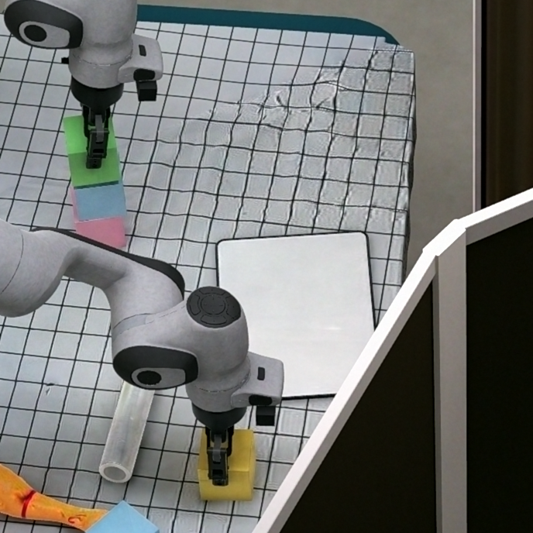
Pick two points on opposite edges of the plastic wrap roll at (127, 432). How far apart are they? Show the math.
True size: about 4.6 cm
Edges: (110, 428), (141, 437)
Size in the image = sqrt((141 - 110)^2 + (437 - 428)^2) = 32 px
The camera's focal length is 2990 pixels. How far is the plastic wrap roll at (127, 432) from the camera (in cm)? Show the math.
Depth = focal length * true size / size in the image = 2990 * 4.6 / 32 = 429.8 cm
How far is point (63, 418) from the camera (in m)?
4.237
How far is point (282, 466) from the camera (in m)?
4.175
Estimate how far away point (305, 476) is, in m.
2.921
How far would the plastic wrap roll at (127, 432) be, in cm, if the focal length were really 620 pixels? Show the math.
Depth = focal length * true size / size in the image = 620 * 4.6 / 32 = 89.1 cm
